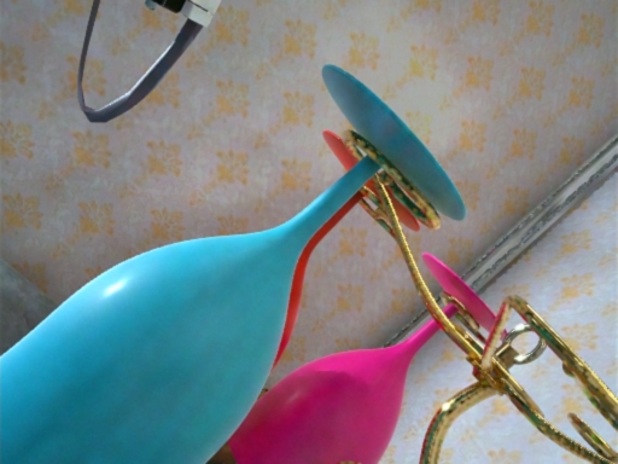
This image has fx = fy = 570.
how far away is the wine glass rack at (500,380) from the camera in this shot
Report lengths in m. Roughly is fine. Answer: About 0.25 metres.
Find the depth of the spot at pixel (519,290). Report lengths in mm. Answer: Somewhere near 889 millimetres.
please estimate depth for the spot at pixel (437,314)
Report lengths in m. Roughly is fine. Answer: Approximately 0.26 metres.
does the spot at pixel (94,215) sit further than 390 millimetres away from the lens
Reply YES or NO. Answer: YES
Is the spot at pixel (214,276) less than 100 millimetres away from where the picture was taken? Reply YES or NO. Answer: NO
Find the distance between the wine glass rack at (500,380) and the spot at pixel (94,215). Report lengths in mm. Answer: I get 661 millimetres.
